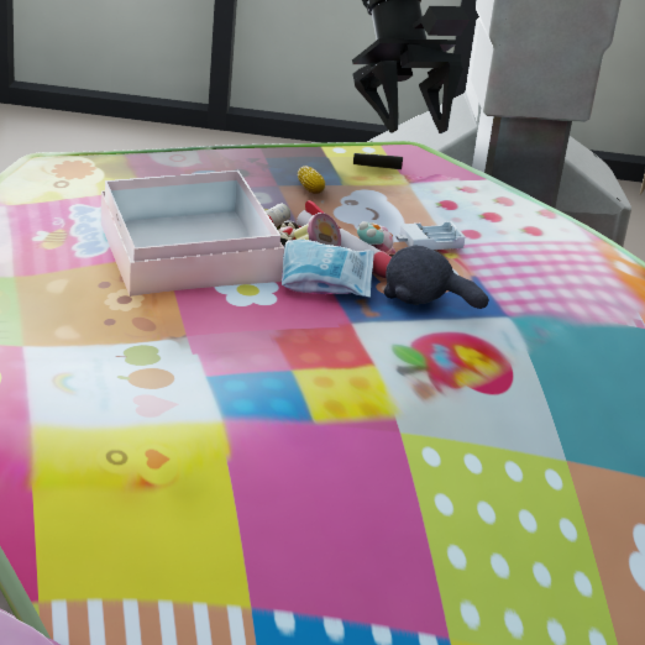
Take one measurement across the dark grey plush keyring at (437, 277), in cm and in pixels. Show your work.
Actual size ~ 10.8 cm
Edge pixels: (385, 271), (474, 282)
Apparent size = sqrt((474 - 385)**2 + (282 - 271)**2) = 90 px
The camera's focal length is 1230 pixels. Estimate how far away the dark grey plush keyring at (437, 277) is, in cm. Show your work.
Distance = focal length * actual size / apparent size = 1230 * 10.8 / 90 = 147.6 cm
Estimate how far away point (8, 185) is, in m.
1.833
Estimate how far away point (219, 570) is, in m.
1.156
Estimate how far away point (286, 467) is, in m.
1.250
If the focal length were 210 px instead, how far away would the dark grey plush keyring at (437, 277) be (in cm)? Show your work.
Distance = focal length * actual size / apparent size = 210 * 10.8 / 90 = 25.2 cm
